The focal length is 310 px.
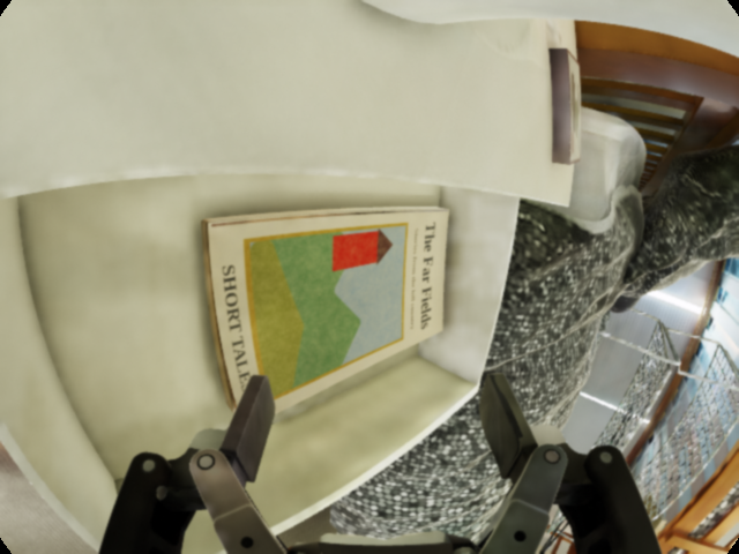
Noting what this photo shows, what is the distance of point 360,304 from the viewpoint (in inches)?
7.84

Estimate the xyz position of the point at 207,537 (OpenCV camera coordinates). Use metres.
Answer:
(-0.084, 0.135, 0.106)

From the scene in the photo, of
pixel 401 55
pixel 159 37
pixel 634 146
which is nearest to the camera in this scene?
pixel 159 37

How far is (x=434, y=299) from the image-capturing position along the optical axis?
0.847 ft

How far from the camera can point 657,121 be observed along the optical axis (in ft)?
0.920

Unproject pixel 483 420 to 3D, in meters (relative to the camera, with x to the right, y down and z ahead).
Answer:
(0.045, 0.057, 0.109)

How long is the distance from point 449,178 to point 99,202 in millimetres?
139

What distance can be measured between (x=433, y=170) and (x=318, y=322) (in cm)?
12.1

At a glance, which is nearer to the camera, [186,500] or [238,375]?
[186,500]

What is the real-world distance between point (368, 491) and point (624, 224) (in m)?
0.516

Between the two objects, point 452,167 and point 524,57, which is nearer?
point 452,167

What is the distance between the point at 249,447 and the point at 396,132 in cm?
10.3

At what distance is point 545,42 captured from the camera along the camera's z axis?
0.124 m

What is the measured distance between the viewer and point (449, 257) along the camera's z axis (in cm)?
26.4

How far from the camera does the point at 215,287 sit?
0.130m

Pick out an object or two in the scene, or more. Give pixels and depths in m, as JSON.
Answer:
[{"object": "white wire rack", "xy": [674, 362], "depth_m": 0.316}, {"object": "book", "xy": [387, 264], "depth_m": 0.209}]

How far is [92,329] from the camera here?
10.4 cm

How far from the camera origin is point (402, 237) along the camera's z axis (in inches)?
8.41
